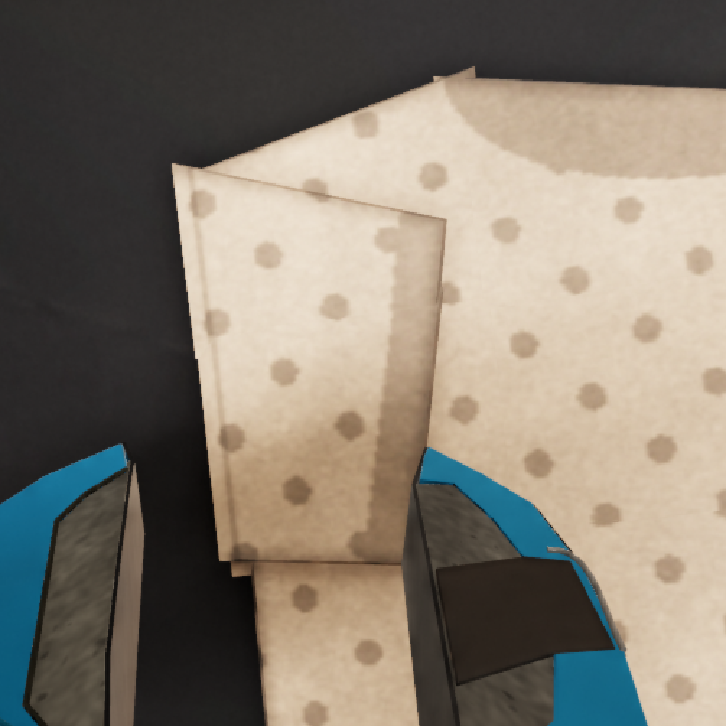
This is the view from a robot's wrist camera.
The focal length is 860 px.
the spot at (207, 699) left-right relation to gripper: Left
the spot at (207, 699) z-depth: 10.7 in
gripper approach offset of the spot at (684, 705): 1.4 in
wrist-cam end effector alignment to the spot at (684, 705): Right 4.8 in, down 4.2 in
